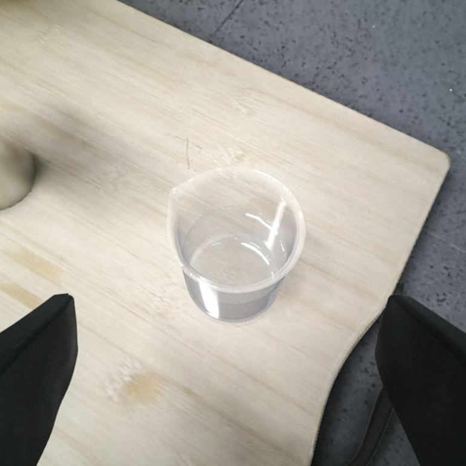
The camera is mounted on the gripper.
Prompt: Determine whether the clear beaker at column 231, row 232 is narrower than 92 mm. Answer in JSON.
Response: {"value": true}

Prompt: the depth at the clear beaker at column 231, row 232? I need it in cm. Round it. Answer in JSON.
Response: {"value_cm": 19}

